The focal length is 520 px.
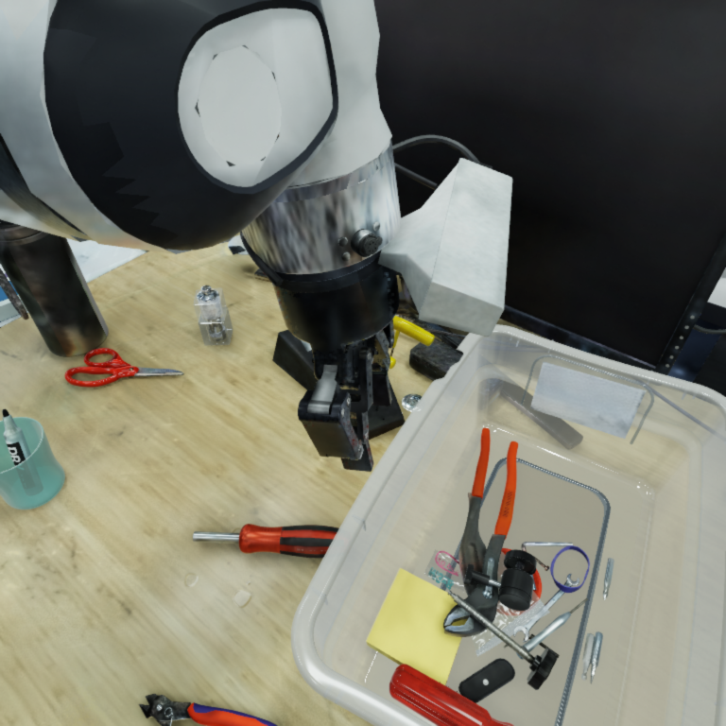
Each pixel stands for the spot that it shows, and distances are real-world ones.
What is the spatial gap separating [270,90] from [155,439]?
1.861 ft

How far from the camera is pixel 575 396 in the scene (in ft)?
1.88

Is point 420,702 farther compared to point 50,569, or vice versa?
point 50,569

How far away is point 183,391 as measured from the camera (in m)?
0.71

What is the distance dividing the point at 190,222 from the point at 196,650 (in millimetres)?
447

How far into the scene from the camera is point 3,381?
727mm

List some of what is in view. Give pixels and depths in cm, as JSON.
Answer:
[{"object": "red nut driver", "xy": [413, 687], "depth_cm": 42.6}, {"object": "red-black screwdriver", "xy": [274, 537], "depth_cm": 52.4}, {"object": "black water bottle", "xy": [62, 328], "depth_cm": 72.3}]

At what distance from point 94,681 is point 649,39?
76.1 centimetres

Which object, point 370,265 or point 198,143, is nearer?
point 198,143

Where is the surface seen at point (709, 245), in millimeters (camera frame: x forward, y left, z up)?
(517, -342, 116)

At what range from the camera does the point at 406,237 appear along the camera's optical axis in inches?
10.85

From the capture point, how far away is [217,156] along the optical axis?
156 millimetres

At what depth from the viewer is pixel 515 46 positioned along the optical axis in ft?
1.81

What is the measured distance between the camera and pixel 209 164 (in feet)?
0.51

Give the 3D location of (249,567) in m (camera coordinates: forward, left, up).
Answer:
(0.531, 0.115, -0.207)

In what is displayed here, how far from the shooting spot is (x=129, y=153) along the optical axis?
0.14m

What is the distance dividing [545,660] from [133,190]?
1.529 feet

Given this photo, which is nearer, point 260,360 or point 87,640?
point 87,640
